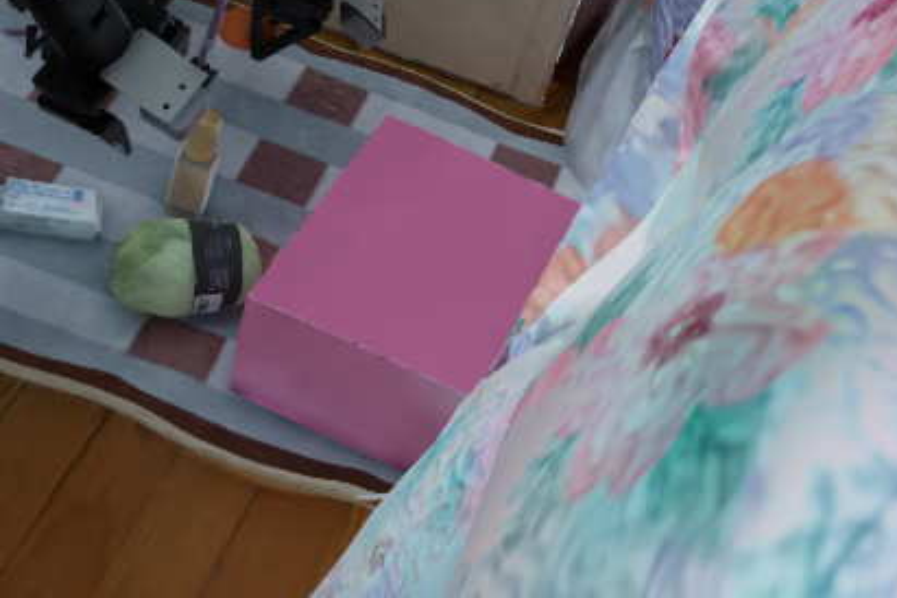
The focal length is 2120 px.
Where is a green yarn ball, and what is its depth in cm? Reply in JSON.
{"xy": [147, 282], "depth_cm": 175.8}
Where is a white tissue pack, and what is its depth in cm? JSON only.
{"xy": [84, 217], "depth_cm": 183.3}
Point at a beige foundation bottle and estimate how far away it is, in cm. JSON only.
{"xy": [193, 186], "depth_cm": 188.1}
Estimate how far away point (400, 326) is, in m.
1.73
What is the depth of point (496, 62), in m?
2.18
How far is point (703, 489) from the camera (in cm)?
79.4
